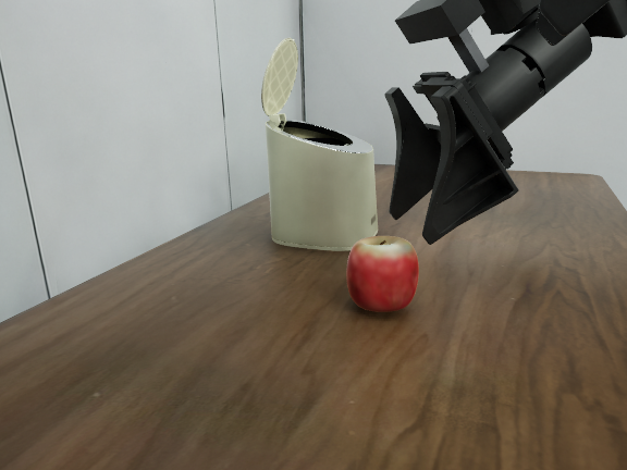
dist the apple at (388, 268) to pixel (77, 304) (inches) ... 12
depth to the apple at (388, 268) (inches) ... 17
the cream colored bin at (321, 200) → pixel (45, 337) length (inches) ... 13
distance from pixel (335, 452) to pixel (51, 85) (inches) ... 21
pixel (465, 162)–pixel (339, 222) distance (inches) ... 9
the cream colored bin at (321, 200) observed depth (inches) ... 23
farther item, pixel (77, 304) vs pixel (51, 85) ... pixel (51, 85)
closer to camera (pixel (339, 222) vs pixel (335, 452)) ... pixel (335, 452)
